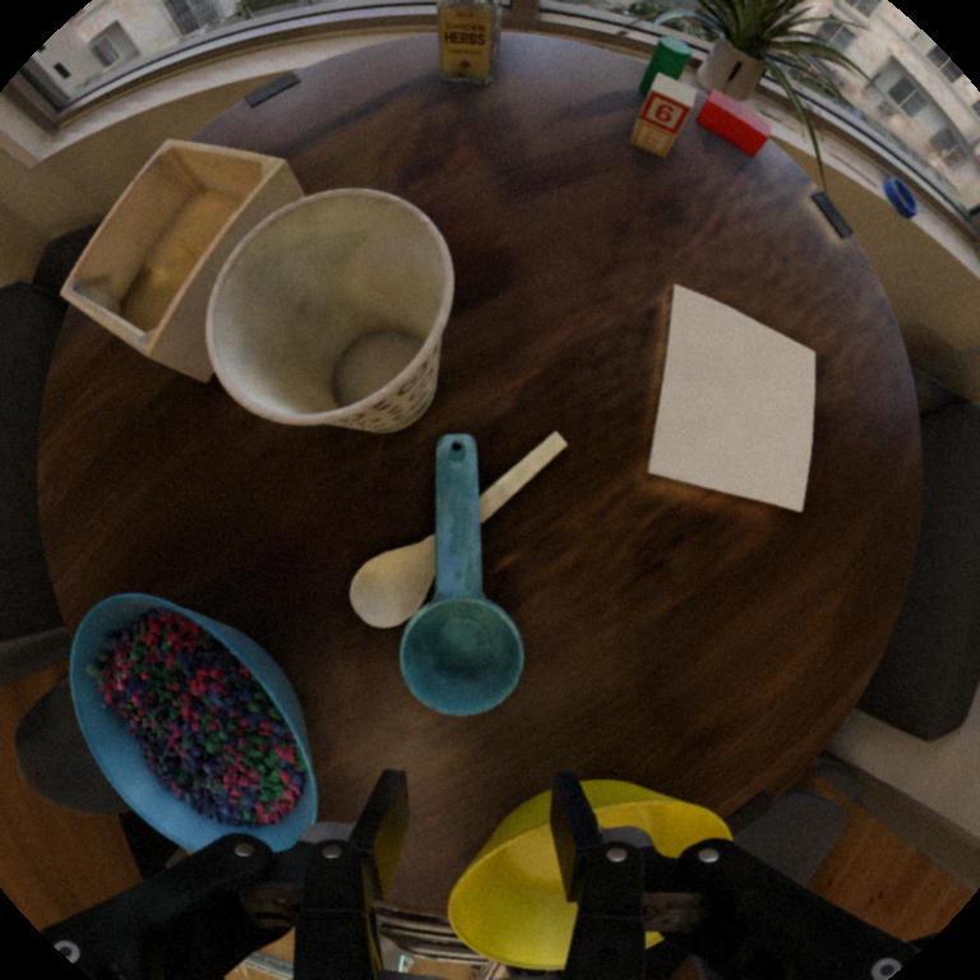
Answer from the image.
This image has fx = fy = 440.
Operator: Describe the move, relative to the hand, that would put the fingertips at the jar near x=460, y=26. (Unit: inches) Use a full sentence.
Robot: The move is 0.7 in left, 16.8 in up and 1.5 in forward.
Operator: how much to move the arm left or right and up or down so it lines up with the white paper cup near x=283, y=301
(Unit: inches) Tell me briefly.
Robot: 3.3 in left and 6.9 in up, roughly.
Operator: Left or right of the gripper: the blue bowl near x=125, y=750? Tell me briefly.
Robot: For the blue bowl near x=125, y=750, it's left.
Operator: What move in the plane at right angles to the fingers makes the tool tip face the blue ladle near x=466, y=634 head-on (inches)? Tell me briefly.
Robot: Approximately 0.4 in left and 0.9 in up.
Operator: Compute the lateral displacement of the white napkin near x=711, y=439 from the center of the fingertips. (Unit: inches) Tell me briefly.
Robot: From here, 5.4 in right.
Operator: How far should you strafe to line up with the white spoon near x=392, y=587 (inches)? Tell me briefly.
Robot: Just about 2.0 in left.
